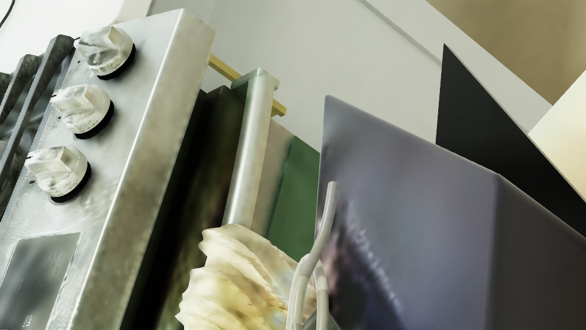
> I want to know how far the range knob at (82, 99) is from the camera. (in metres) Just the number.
1.30
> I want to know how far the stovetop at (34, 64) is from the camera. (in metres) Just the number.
1.48
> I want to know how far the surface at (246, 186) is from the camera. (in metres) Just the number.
1.33
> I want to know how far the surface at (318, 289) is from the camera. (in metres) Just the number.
0.95
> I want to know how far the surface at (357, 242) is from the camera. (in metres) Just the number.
0.96
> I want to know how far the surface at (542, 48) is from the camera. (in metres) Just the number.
2.45
